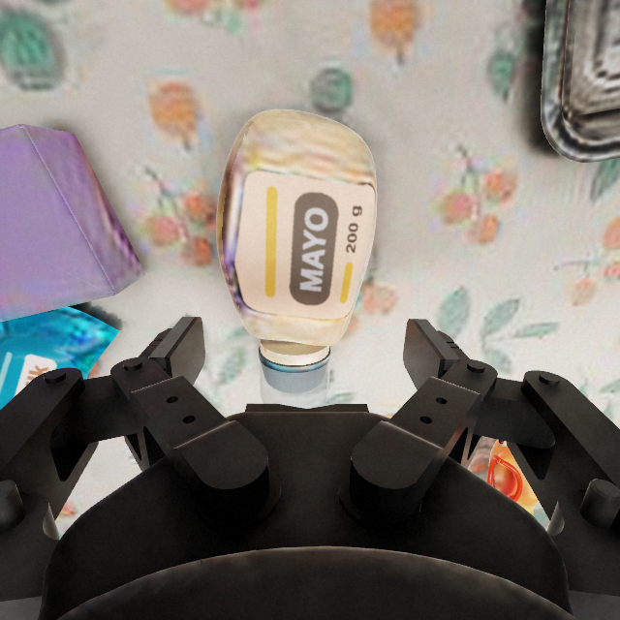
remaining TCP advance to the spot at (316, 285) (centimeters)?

That'd be 2.9 cm.

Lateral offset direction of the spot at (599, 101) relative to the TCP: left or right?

Looks like right.

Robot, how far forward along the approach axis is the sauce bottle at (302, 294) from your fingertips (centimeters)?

2.9 cm in the pointing direction.

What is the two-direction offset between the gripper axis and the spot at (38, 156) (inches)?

The sideways and vertical offset from the gripper's axis to the spot at (38, 156) is 4.5 in to the left and 2.8 in up.

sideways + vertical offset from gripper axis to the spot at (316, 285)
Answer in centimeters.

The in-plane displacement from the gripper axis to the spot at (316, 285) amounts to 0.6 cm to the right and 1.3 cm up.

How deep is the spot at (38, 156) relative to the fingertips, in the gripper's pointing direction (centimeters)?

2.6 cm ahead.

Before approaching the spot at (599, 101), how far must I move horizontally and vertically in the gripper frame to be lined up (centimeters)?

It's 15.6 cm to the right and 10.1 cm up in the gripper's frame.

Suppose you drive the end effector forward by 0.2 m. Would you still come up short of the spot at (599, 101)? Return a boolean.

False

